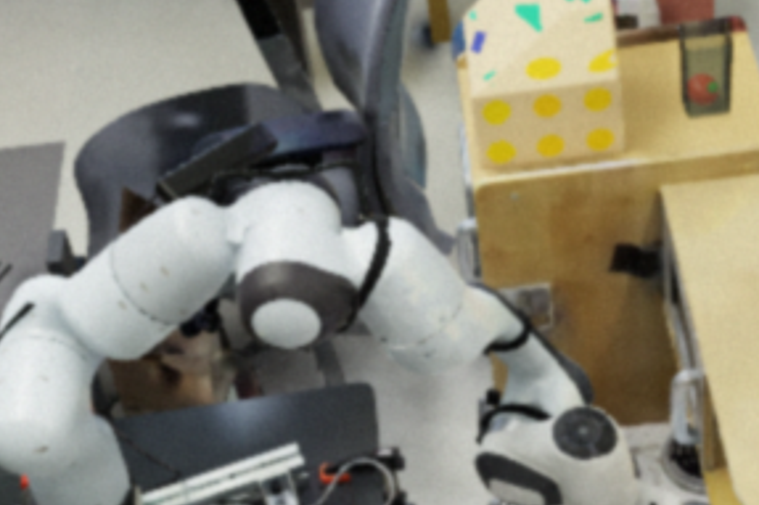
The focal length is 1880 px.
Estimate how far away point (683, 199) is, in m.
2.286
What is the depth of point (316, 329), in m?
1.864
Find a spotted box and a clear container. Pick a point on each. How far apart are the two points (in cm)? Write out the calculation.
Spotted box: pixel (522, 48), depth: about 225.5 cm
Clear container: pixel (704, 40), depth: about 234.2 cm
Offset across the image: about 23.5 cm
Depth offset = 234.2 - 225.5 = 8.7 cm
Total distance = sqrt(offset across the image^2 + depth offset^2) = sqrt(23.5^2 + 8.7^2) = 25.1 cm
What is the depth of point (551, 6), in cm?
226.2
